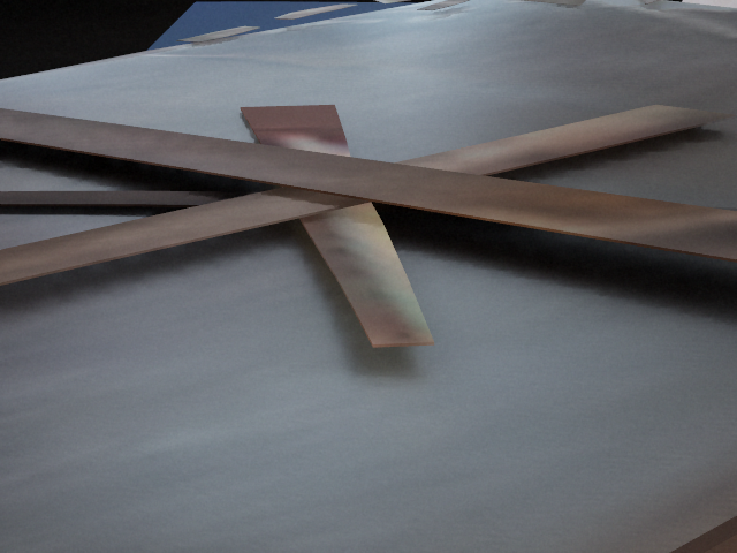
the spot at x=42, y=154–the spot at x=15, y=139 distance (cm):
1
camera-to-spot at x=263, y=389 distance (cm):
45
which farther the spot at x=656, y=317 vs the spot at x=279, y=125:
spot at x=279, y=125
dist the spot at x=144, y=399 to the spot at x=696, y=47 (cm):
40
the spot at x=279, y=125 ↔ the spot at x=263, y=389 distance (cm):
24
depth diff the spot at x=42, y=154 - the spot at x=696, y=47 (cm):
-14
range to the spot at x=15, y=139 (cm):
65
